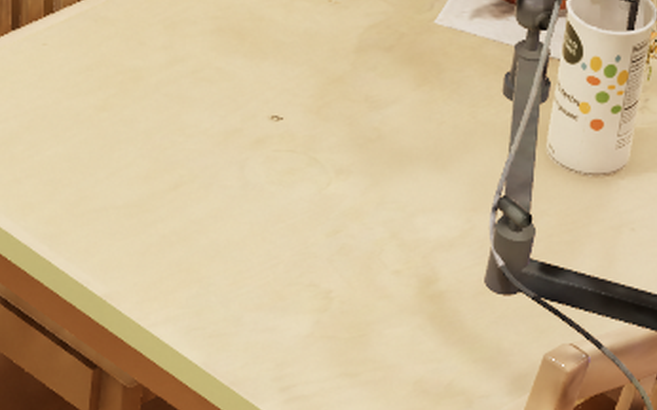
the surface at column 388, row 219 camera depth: 4.31 m
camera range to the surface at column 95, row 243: 4.23 m
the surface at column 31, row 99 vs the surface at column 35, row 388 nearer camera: the surface at column 31, row 99
